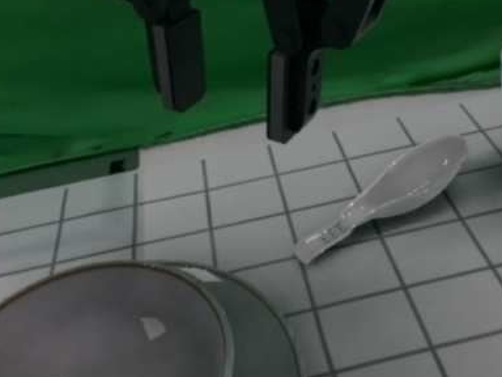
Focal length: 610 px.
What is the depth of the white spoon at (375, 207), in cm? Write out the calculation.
Actual span ≈ 12.2 cm
Opposite edges: (302, 262), (465, 140)
Apparent span = sqrt((465 - 302)^2 + (262 - 140)^2) = 204 px
Distance from the camera = focal length * actual span / apparent span = 610 * 12.2 / 204 = 36.5 cm
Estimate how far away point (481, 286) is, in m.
0.31
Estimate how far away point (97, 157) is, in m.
0.44
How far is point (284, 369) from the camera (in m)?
0.27
